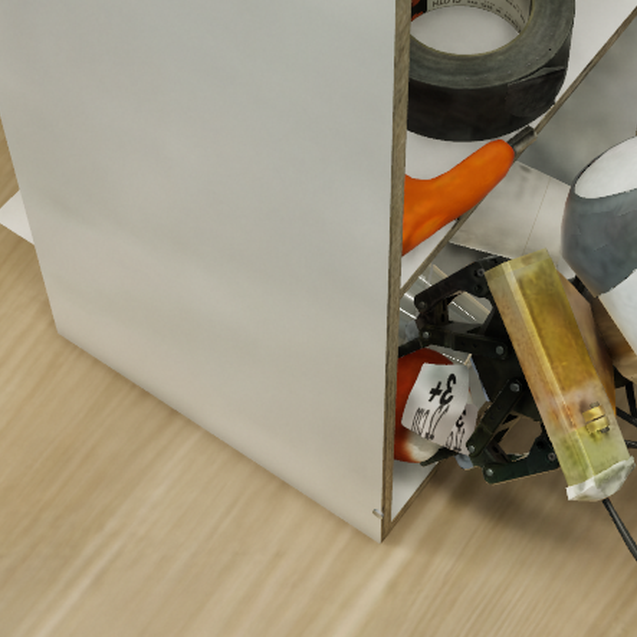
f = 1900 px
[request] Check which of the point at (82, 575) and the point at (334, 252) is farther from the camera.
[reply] That would be the point at (82, 575).
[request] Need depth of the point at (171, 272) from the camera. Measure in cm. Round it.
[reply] 119 centimetres, roughly.
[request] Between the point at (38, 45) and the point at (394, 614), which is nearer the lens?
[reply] The point at (38, 45) sits closer.
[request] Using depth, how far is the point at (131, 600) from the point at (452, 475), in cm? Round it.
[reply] Roughly 24 centimetres in a straight line.
